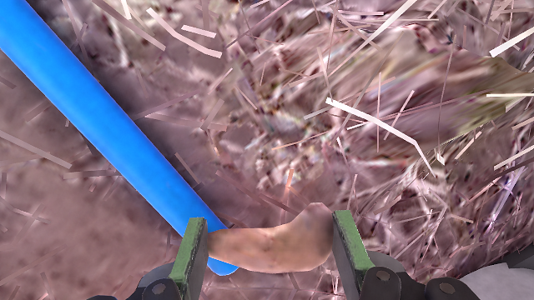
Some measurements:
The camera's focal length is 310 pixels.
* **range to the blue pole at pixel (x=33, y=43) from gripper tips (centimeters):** 15.6
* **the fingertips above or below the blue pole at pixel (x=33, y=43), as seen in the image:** below
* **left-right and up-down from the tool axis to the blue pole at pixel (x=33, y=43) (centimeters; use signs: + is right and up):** (-12.3, 8.5)
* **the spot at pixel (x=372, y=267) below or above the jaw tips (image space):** below
